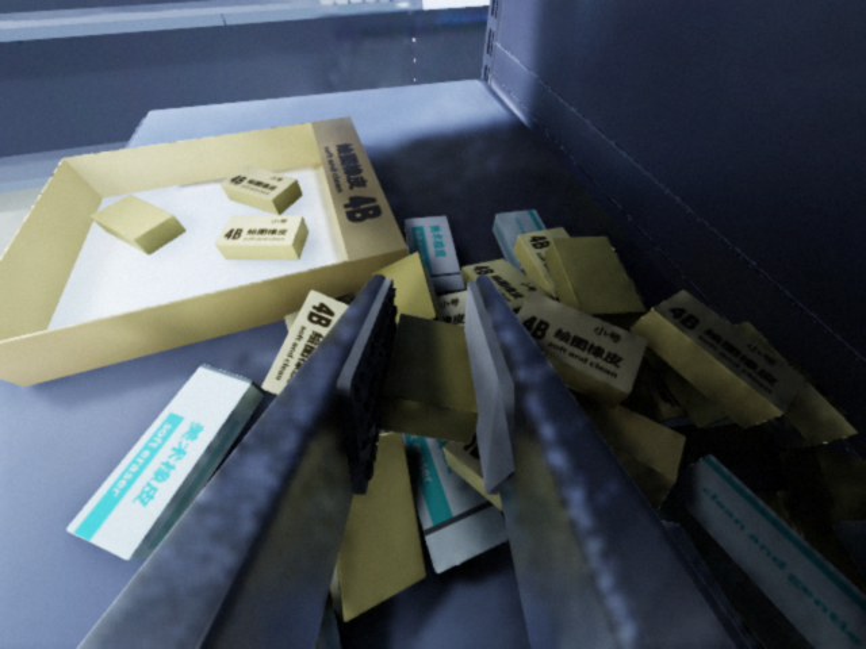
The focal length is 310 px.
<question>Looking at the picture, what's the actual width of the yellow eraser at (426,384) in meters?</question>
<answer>0.020</answer>
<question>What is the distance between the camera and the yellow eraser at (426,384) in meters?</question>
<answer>0.068</answer>
